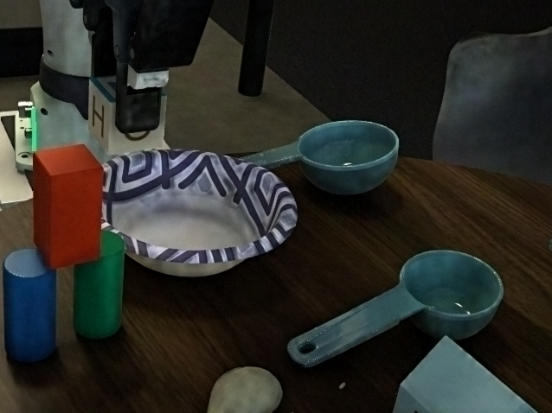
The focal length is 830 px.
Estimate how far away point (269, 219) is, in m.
0.59
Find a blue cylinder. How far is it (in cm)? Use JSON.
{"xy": [21, 314], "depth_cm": 45.6}
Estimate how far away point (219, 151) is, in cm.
127.0
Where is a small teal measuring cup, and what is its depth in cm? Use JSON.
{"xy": [455, 287], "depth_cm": 55.5}
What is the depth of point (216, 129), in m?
1.34
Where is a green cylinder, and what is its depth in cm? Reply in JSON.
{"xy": [99, 289], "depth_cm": 47.8}
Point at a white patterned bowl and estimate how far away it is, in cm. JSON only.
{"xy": [176, 194], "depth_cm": 63.4}
